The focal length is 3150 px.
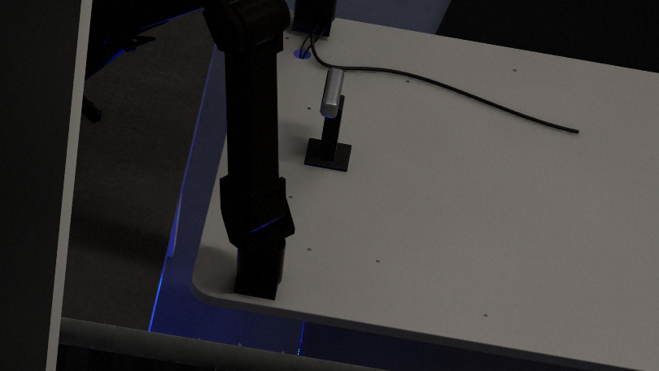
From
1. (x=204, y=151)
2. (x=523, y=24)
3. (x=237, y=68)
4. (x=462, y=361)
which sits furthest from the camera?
(x=523, y=24)

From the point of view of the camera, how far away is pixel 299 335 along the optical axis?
519.2 centimetres

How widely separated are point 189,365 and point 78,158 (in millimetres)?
1439

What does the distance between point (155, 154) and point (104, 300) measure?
0.33 m

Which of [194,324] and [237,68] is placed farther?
[194,324]

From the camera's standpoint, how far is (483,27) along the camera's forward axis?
5.93m

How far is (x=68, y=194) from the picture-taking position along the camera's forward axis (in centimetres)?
264.2

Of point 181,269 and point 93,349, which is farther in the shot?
point 181,269

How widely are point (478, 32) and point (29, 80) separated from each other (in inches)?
135.54

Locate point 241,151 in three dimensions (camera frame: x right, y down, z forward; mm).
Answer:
(-111, -42, 3968)

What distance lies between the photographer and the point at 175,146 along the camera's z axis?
4313 mm

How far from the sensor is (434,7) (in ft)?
19.74

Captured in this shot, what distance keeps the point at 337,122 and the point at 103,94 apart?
34.4 cm

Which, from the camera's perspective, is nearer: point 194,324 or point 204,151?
point 194,324

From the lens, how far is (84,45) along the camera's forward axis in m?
2.56

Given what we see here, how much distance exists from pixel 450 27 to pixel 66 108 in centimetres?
342.1

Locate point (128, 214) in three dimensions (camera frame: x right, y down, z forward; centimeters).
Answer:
(-26.7, 3.8, 417.9)

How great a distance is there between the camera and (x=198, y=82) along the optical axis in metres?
4.44

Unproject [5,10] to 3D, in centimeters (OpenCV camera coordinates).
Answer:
(-25.5, -13.7, 248.2)

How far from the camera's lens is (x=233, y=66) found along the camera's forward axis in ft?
12.84

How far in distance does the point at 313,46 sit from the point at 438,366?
534mm

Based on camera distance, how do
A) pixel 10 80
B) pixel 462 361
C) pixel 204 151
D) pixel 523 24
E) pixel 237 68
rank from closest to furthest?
1. pixel 10 80
2. pixel 237 68
3. pixel 462 361
4. pixel 204 151
5. pixel 523 24

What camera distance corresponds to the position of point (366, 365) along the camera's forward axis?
14.047 ft
